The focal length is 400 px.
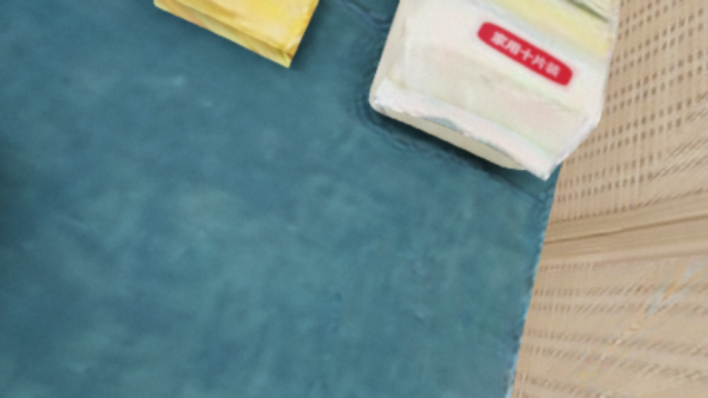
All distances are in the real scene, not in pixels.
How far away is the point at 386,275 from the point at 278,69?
126mm

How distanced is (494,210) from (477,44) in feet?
0.355

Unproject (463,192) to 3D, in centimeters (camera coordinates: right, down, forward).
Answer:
(6.6, -0.4, 24.3)

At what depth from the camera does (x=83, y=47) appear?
0.190m

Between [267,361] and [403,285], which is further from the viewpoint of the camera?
[403,285]

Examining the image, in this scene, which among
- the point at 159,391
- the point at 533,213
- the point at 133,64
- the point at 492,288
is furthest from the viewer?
the point at 533,213

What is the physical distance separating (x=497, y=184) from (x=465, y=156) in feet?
0.089

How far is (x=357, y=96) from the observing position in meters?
0.233

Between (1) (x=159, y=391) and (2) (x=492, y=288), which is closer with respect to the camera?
(1) (x=159, y=391)

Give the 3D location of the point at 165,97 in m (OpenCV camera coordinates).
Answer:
(-0.092, -0.050, 0.197)

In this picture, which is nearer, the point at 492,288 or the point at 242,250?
the point at 242,250

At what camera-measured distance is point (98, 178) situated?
18.1 cm

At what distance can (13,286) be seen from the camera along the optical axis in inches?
6.40

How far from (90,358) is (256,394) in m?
0.070

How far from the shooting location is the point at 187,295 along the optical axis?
0.599 feet

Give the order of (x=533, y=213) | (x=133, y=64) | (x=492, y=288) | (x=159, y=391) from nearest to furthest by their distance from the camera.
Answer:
(x=159, y=391)
(x=133, y=64)
(x=492, y=288)
(x=533, y=213)

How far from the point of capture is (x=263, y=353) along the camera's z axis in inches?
7.40

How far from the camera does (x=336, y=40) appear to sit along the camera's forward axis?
23.6cm

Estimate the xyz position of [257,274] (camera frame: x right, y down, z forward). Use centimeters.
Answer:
(-4.6, 3.6, 19.4)

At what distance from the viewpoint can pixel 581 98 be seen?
7.48 inches

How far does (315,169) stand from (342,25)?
91mm

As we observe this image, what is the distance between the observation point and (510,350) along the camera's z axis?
231 mm

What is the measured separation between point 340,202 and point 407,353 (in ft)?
0.283
